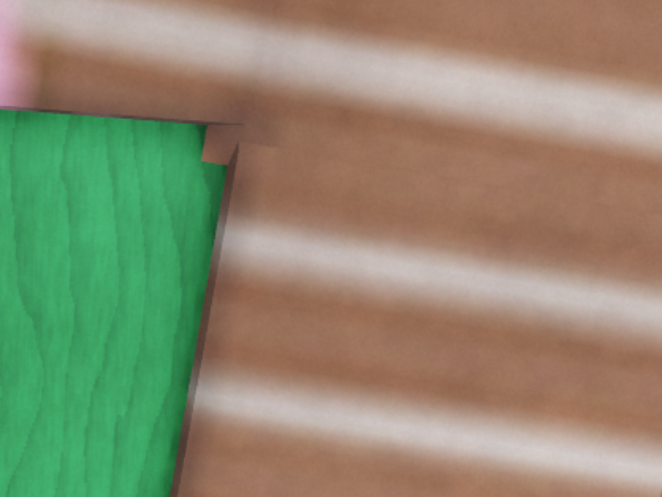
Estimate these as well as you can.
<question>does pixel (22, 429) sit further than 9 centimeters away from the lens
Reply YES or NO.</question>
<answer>YES</answer>
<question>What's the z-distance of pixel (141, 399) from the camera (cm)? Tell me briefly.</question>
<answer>The distance between the lens and pixel (141, 399) is 22.2 centimeters.</answer>
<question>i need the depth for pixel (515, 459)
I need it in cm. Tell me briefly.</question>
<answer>Pixel (515, 459) is at a depth of 22.2 centimeters.</answer>
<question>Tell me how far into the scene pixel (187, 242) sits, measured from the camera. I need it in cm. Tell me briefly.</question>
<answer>The camera's distance to pixel (187, 242) comes out to 21.2 centimeters.</answer>
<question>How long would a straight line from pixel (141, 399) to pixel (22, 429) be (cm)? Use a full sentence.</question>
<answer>In the real scene, pixel (141, 399) and pixel (22, 429) are separated by 2.0 centimeters, point to point.</answer>
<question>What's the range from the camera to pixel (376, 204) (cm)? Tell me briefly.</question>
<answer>The camera's distance to pixel (376, 204) comes out to 20.5 centimeters.</answer>
